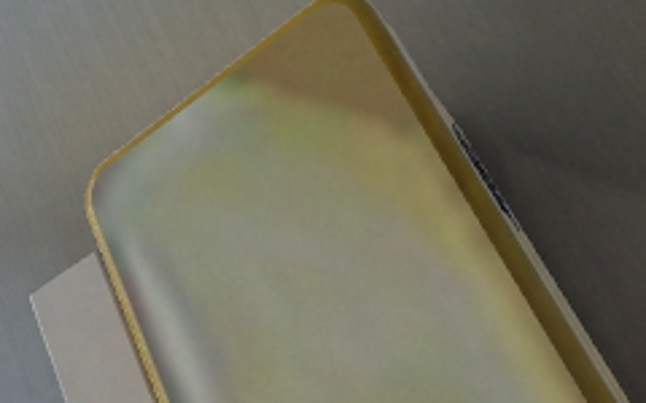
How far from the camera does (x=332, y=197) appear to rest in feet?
1.12

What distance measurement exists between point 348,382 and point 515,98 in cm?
22.4

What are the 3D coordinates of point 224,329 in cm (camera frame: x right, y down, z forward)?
(-3.7, 4.8, 34.5)

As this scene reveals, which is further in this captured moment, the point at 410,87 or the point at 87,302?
the point at 87,302

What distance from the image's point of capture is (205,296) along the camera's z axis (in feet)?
1.15

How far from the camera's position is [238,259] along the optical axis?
35.0cm

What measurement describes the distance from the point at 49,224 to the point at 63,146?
0.05 metres

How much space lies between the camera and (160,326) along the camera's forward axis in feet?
1.17

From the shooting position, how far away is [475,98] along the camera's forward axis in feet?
1.64

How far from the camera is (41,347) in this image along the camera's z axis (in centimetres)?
56.8

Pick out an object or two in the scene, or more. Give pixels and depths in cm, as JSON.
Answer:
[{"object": "yellow box", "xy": [300, 369], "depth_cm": 33.0}]

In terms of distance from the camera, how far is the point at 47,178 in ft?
1.96

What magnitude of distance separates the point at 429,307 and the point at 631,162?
0.19 meters

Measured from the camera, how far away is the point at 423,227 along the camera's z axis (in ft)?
1.07

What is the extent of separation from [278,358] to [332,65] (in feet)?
0.37

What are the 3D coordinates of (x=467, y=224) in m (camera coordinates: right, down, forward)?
(0.048, 0.008, 0.320)
